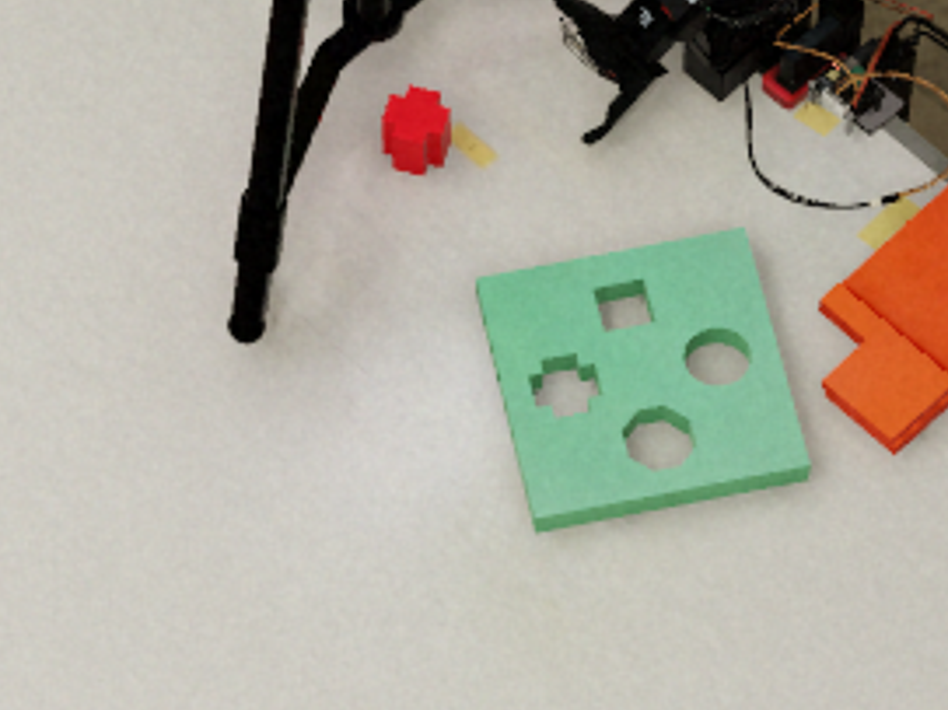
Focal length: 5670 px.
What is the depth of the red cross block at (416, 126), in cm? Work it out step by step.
Physical size ≈ 5.6 cm
Edges: (416, 87), (416, 174)
Size in the image = 174 − 87 = 87 px
Depth = focal length × physical size / size in the image = 5670 × 5.6 / 87 = 365.0 cm
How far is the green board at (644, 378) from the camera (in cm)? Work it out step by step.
Physical size ≈ 17.4 cm
Edges: (504, 406), (779, 352)
Size in the image = √((779 − 504)² + (406 − 352)²) = 280 px
Depth = focal length × physical size / size in the image = 5670 × 17.4 / 280 = 352.3 cm
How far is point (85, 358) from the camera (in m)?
3.524
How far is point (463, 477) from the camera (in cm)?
348.4
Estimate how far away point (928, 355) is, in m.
3.514
